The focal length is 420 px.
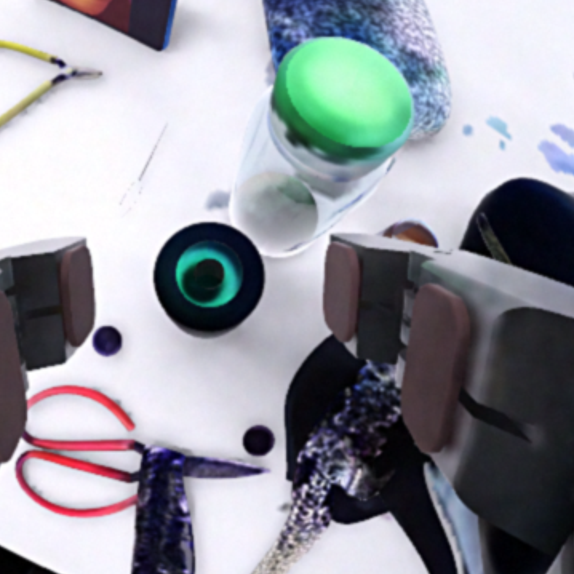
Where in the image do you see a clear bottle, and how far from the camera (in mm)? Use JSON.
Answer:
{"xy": [306, 211], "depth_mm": 180}

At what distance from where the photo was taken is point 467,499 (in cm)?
6.1

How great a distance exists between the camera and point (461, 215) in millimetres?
330

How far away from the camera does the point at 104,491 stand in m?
0.251

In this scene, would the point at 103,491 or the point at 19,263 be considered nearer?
the point at 19,263

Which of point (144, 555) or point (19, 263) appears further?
point (144, 555)

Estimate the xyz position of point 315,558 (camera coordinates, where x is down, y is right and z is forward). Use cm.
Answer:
(20.7, 3.0, 27.7)

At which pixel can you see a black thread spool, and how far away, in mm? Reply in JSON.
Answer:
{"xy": [199, 255], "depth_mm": 168}

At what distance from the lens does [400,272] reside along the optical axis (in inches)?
4.50

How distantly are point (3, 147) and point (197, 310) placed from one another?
0.236 meters

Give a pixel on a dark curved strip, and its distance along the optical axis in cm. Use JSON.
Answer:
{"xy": [165, 531], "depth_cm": 25.0}

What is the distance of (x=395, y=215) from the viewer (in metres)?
0.316

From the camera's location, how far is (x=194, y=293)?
0.543 feet

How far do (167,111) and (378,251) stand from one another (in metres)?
0.242

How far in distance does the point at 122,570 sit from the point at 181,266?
0.809 ft

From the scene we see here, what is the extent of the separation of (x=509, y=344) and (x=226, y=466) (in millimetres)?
249

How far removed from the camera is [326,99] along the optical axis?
135mm

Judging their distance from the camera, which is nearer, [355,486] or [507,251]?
[507,251]

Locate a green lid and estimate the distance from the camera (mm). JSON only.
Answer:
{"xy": [325, 79], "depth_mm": 136}

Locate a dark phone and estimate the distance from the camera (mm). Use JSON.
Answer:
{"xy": [120, 5], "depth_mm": 263}

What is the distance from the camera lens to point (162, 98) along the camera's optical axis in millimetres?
290

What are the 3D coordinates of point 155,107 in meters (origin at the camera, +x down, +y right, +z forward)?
(-0.138, -0.094, 0.289)
